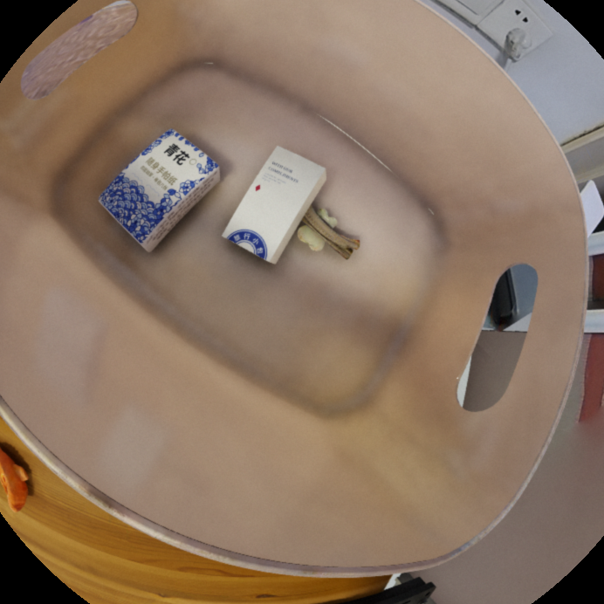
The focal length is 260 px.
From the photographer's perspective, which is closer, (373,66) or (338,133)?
(373,66)

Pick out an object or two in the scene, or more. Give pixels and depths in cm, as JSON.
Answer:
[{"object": "small white box", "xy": [282, 172], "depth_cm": 12.0}]

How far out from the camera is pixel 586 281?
0.206 ft

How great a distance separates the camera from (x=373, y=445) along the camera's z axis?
110 millimetres

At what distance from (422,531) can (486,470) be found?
0.109ft

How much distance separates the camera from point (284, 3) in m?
0.079

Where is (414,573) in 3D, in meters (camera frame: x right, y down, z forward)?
(0.317, 0.801, 0.410)

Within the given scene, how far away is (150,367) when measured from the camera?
0.076 metres

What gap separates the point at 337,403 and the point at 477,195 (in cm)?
16.1

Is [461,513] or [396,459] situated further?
[396,459]

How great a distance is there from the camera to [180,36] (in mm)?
101

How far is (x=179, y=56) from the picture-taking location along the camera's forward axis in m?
0.119

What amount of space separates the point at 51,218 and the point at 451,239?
0.888ft

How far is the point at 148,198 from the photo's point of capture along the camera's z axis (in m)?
0.110

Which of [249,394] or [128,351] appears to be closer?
[128,351]

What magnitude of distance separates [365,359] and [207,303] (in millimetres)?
99

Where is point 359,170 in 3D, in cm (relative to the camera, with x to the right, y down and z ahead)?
(3.9, -9.0, 16.0)

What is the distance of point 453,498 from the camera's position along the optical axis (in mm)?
62
